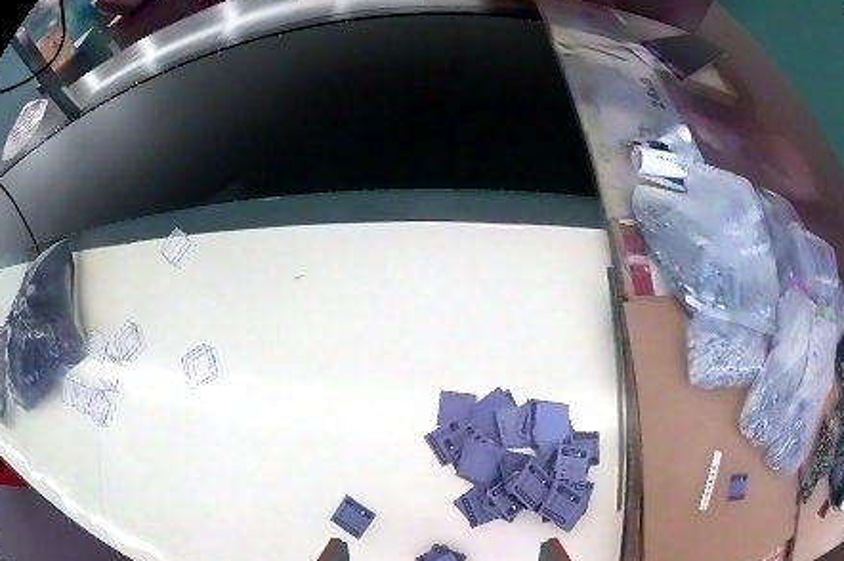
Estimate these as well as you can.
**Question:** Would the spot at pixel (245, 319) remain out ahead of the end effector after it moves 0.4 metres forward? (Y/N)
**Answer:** N

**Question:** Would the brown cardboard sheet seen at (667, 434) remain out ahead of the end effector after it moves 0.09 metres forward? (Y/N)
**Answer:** Y

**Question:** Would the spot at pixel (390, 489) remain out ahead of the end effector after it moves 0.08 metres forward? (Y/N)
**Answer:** Y

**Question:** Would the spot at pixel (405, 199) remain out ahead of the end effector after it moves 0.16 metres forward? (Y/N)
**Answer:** Y

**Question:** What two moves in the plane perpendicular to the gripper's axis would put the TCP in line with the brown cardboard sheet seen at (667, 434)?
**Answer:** Right: 206 millimetres; down: 11 millimetres

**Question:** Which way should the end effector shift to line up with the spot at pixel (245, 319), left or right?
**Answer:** Left

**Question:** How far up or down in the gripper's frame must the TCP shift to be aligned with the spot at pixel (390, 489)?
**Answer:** Down: 53 millimetres

